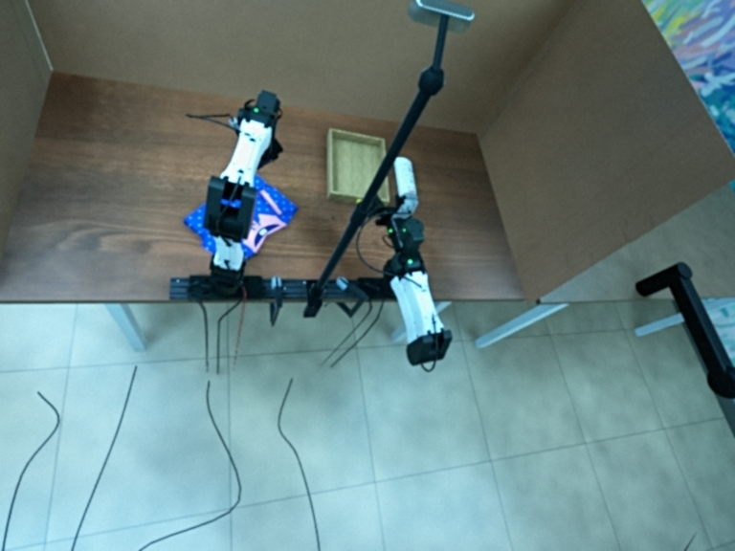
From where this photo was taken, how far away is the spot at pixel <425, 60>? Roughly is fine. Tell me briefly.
1.5 meters, roughly.

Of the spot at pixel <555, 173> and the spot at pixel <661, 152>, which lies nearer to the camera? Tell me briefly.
The spot at pixel <661, 152>, it seems.

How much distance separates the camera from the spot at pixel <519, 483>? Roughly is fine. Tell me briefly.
Roughly 2.0 meters from the viewpoint.

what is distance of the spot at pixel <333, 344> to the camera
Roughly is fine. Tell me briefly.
Estimated at 2.0 meters.

